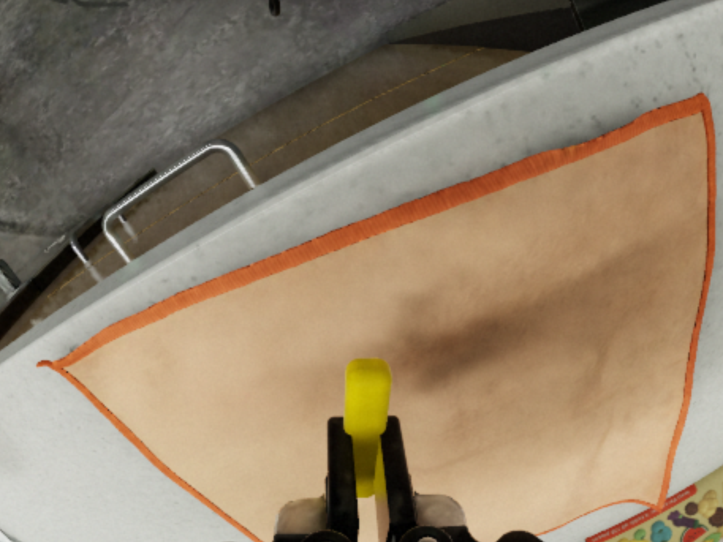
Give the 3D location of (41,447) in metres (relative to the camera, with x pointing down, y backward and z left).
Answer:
(0.105, -0.187, 0.183)

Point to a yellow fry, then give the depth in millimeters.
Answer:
(369, 422), 106 millimeters

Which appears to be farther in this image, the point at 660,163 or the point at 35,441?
the point at 35,441

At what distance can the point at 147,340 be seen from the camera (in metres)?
0.144

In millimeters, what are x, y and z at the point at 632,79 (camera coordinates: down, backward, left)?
(-61, -112, -89)

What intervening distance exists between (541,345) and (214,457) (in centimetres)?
15.5

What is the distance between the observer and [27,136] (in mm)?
882

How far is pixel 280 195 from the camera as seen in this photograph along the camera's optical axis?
0.127m

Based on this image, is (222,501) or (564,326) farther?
(222,501)

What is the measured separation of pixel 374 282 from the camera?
13.9 cm

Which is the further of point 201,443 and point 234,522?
point 234,522

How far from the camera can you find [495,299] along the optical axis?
0.147 metres

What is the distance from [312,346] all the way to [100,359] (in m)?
0.087

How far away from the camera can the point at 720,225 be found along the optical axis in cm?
14.1

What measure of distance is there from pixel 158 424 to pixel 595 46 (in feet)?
0.734

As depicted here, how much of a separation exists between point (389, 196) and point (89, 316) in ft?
0.398

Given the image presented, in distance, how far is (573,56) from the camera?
0.358ft

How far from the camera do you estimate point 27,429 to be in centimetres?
17.9
